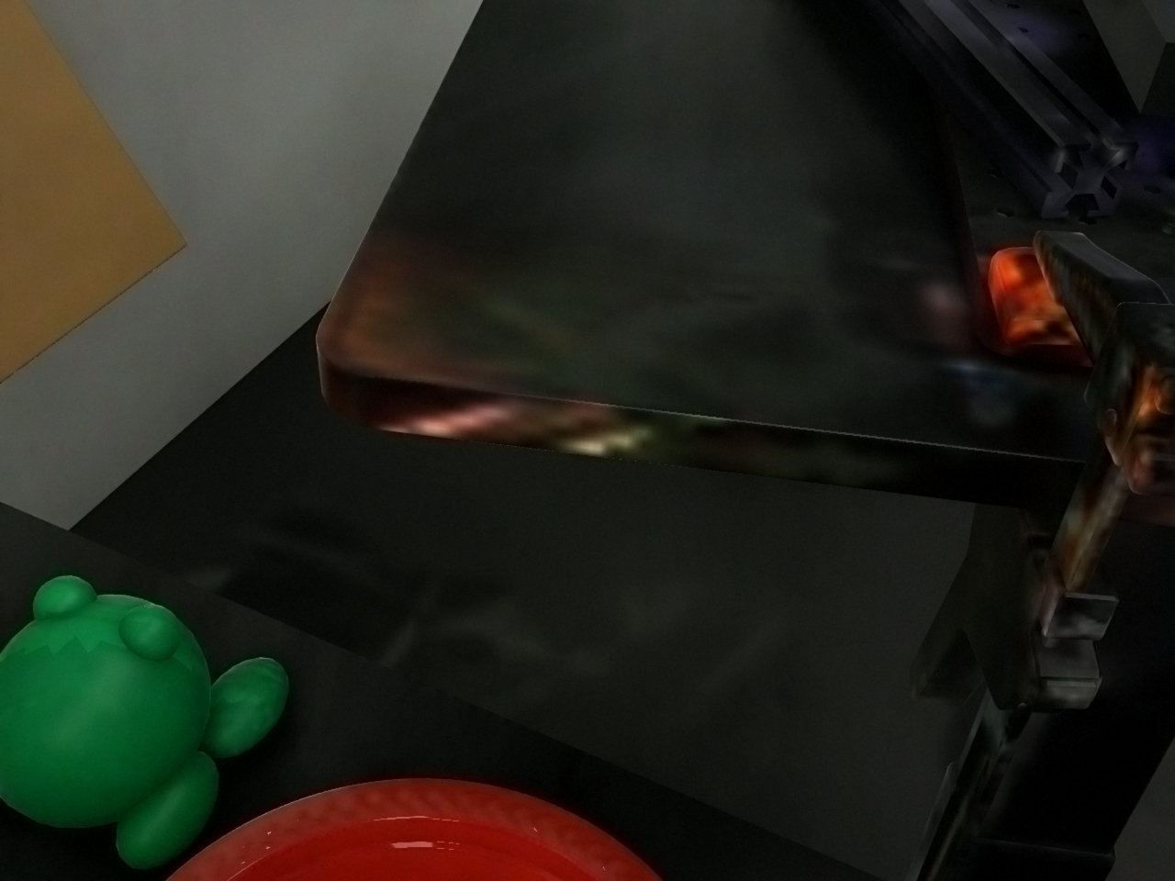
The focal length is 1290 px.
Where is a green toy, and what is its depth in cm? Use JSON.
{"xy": [116, 677], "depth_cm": 39.7}
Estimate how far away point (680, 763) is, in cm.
134.6
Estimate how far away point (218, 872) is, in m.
0.371
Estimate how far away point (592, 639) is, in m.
1.469
